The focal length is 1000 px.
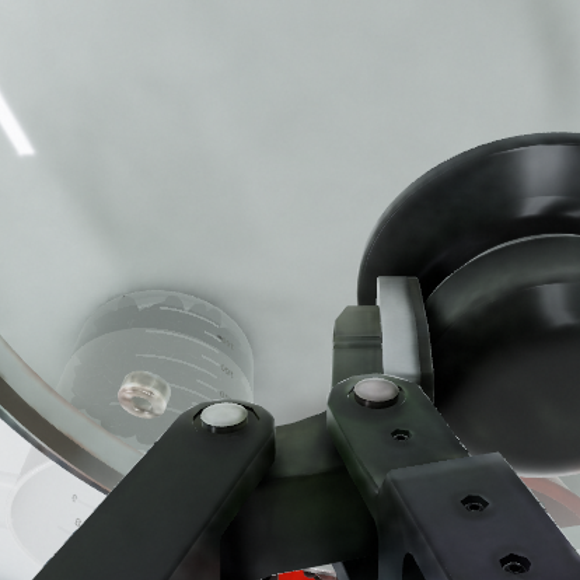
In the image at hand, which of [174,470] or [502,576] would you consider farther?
[174,470]

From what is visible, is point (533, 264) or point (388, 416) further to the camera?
point (533, 264)

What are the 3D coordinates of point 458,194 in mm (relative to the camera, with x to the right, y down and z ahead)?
(26, -15, 154)

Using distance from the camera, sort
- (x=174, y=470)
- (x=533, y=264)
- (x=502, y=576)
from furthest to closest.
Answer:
(x=533, y=264)
(x=174, y=470)
(x=502, y=576)

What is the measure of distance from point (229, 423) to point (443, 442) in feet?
0.080

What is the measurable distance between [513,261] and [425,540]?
64 millimetres

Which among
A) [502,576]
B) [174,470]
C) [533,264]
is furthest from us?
[533,264]

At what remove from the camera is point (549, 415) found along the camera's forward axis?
149 millimetres

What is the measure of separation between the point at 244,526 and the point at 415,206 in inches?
2.50

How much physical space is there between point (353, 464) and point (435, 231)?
58mm

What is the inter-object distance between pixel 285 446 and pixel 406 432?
0.016 meters

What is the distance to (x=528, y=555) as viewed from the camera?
0.086 m

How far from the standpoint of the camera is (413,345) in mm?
136

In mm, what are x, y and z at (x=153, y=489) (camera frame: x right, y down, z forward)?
(-14, 21, 105)

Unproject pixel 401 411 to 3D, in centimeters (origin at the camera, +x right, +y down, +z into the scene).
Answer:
(1.3, 1.4, 11.7)

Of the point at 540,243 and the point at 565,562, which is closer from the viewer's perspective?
the point at 565,562

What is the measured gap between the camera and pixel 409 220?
0.520 ft

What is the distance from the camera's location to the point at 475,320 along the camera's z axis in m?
0.142

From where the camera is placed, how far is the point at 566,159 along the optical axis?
15.0 cm

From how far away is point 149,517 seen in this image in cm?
10.1

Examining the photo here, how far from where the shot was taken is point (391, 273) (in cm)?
16.5

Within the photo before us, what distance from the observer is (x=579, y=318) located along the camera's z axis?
0.139 metres
